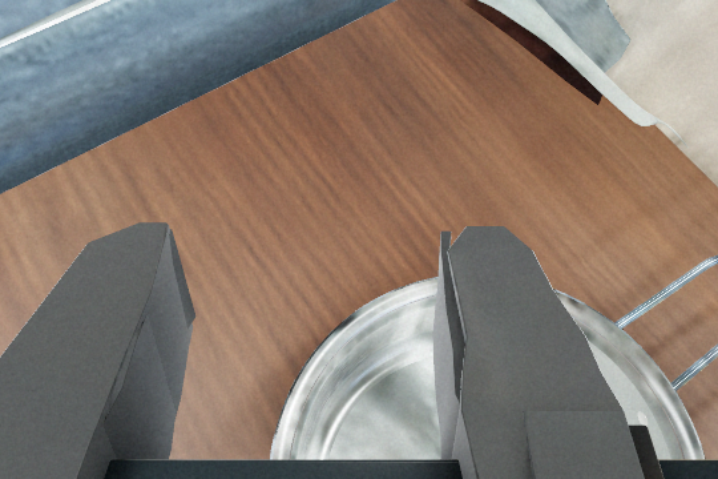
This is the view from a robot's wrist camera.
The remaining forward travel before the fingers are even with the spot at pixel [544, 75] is 5.5in.
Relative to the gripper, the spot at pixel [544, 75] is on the right.
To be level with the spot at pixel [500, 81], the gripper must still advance 5.4in.
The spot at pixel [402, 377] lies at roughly 8.3in from the camera.
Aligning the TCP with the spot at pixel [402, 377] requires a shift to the right.
